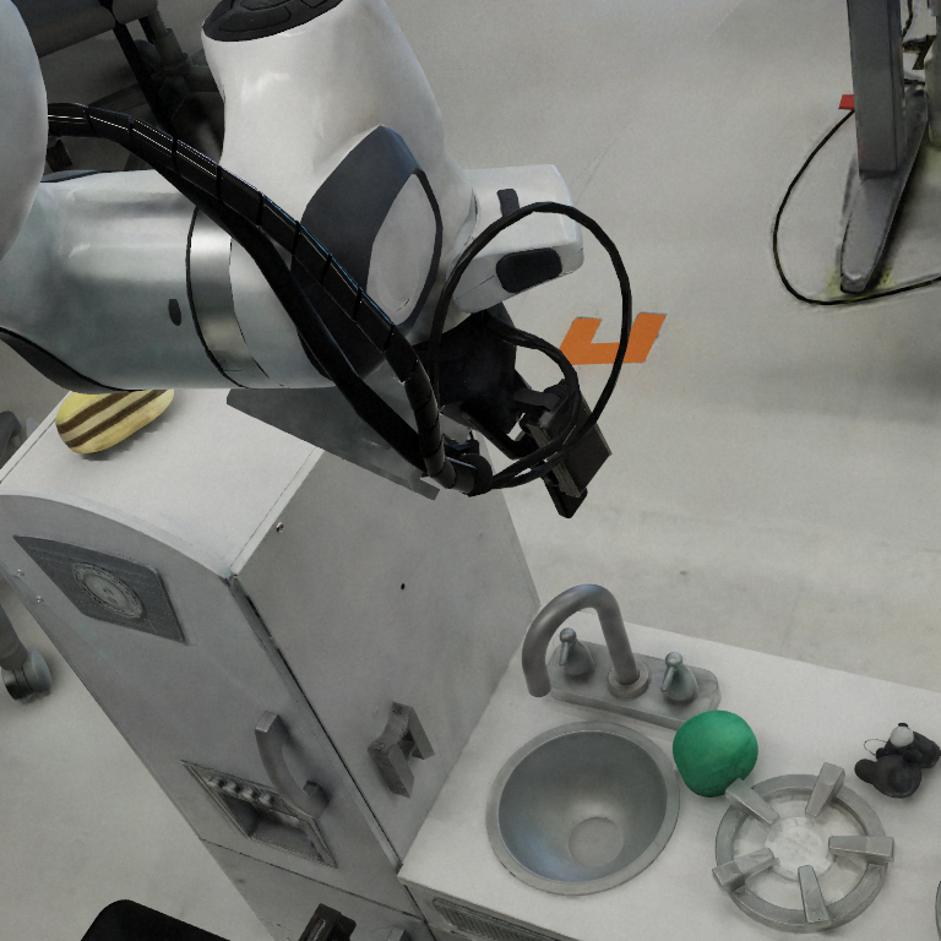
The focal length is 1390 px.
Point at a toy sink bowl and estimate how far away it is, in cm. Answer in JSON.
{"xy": [570, 836], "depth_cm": 121.7}
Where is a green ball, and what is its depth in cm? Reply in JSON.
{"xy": [697, 751], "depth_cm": 111.1}
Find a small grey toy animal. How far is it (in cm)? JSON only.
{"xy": [913, 746], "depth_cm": 109.3}
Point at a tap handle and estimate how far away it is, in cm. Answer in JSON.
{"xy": [687, 690], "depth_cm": 118.1}
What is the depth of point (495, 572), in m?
1.240
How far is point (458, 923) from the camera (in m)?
1.185
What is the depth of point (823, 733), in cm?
115.6
